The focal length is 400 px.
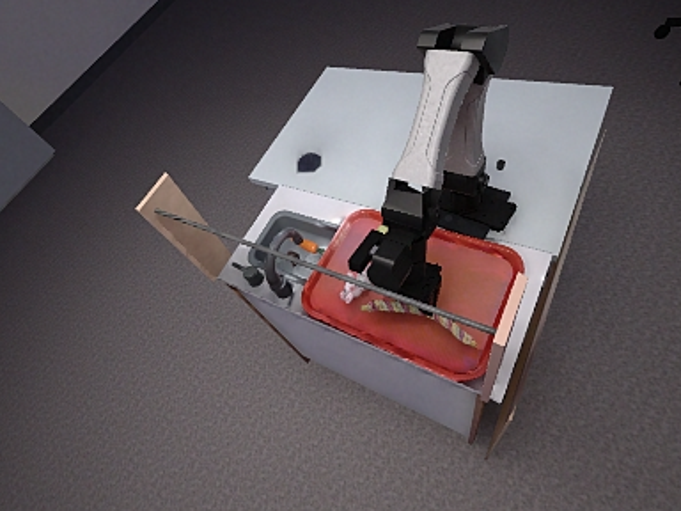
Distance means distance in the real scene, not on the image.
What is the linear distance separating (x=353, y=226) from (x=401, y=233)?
0.36m

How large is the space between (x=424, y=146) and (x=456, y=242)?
0.37 metres

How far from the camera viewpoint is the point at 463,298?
0.82 meters

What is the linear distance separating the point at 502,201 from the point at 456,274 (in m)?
0.20

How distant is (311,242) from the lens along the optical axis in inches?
40.74

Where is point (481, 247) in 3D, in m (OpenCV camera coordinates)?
(0.295, -0.017, 0.864)

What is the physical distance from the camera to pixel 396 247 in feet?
1.99

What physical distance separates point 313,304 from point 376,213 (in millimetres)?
265

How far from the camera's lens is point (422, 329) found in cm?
80.8

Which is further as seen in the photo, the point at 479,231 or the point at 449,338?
the point at 479,231

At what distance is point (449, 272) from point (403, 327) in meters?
0.15

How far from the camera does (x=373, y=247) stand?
739 millimetres

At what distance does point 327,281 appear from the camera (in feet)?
3.01

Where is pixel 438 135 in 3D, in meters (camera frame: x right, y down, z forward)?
(0.135, -0.165, 0.563)

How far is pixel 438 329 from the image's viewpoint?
80.1 cm

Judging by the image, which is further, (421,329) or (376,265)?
(421,329)

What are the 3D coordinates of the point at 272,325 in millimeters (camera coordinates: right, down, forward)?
(-220, 227, 1283)

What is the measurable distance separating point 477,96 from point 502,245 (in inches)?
12.92

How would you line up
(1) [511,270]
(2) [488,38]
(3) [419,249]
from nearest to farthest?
(2) [488,38] < (3) [419,249] < (1) [511,270]

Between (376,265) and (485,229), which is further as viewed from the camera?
(485,229)

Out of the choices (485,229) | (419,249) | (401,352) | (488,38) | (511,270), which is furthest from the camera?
(485,229)

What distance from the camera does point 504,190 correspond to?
3.029 feet

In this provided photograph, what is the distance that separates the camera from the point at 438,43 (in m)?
0.56
